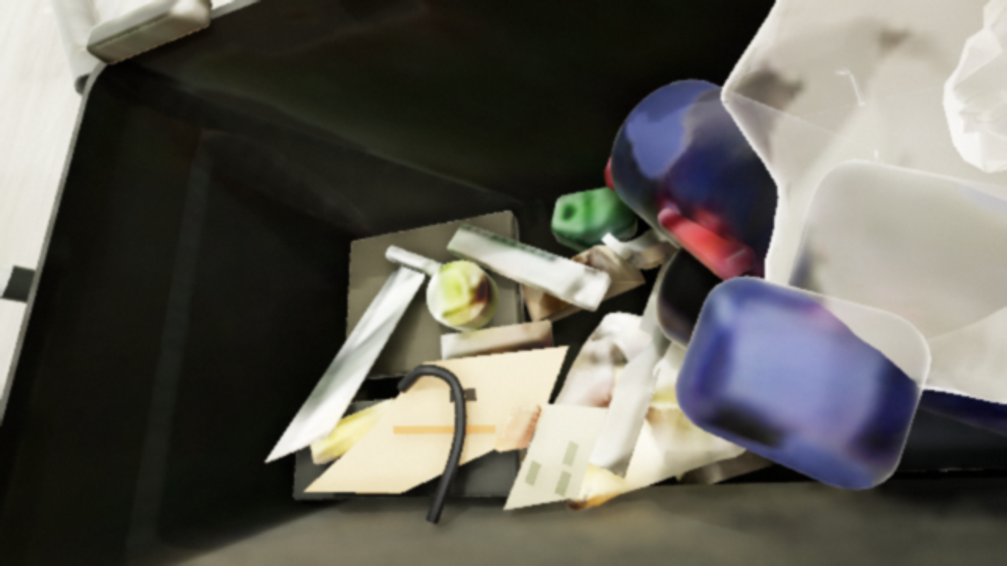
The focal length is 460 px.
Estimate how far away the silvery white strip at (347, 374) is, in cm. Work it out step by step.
Real size ≈ 9.3 cm
Opposite edges: (297, 449), (416, 272)
Size in pixels = sqrt((416 - 297)^2 + (449 - 272)^2) = 213 px
Distance = focal length * real size / size in pixels = 460 * 9.3 / 213 = 20.1 cm
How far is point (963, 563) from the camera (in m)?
0.096
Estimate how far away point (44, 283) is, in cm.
13.1
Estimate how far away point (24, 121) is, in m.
0.438
